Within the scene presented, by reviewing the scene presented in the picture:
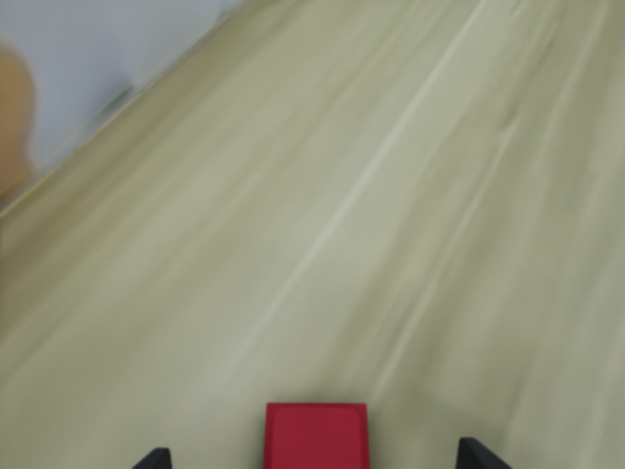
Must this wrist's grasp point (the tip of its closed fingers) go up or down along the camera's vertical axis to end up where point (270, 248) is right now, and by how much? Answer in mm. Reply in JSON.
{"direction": "up", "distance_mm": 43}

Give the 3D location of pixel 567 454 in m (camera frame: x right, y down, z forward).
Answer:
(0.081, 0.070, 0.160)

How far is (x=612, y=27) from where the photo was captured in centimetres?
29.4

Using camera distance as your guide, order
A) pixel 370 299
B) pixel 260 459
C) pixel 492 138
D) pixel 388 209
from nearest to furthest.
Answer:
pixel 260 459
pixel 370 299
pixel 388 209
pixel 492 138

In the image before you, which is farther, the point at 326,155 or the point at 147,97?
the point at 147,97

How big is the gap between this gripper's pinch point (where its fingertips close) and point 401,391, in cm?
7.1

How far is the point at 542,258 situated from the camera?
0.202m

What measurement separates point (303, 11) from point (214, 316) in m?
0.203

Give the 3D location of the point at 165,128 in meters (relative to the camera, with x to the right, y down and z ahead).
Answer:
(-0.071, -0.051, 0.244)

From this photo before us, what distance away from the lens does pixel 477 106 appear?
0.254 m

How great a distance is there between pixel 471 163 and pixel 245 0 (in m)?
0.176

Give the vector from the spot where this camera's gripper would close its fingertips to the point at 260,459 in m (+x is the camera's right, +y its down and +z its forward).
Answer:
(-0.017, 0.022, 0.052)

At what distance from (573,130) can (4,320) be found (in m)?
0.261

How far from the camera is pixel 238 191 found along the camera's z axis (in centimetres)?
22.2

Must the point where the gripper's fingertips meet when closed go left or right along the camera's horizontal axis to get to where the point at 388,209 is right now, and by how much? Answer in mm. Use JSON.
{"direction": "right", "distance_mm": 33}

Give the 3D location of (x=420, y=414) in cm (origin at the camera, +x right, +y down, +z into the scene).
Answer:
(3.6, 6.0, 16.7)

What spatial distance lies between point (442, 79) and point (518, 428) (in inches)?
6.96

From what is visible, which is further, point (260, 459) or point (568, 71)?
point (568, 71)

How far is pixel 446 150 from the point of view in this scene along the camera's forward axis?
23.6 cm

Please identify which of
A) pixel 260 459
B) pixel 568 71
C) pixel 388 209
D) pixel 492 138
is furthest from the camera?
pixel 568 71

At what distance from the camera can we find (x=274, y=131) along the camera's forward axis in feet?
0.798

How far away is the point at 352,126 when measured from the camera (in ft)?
0.805

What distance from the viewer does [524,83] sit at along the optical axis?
26.4 cm

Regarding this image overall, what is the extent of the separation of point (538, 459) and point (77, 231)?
0.627 feet

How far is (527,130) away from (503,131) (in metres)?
0.012

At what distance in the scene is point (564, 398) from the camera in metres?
0.170
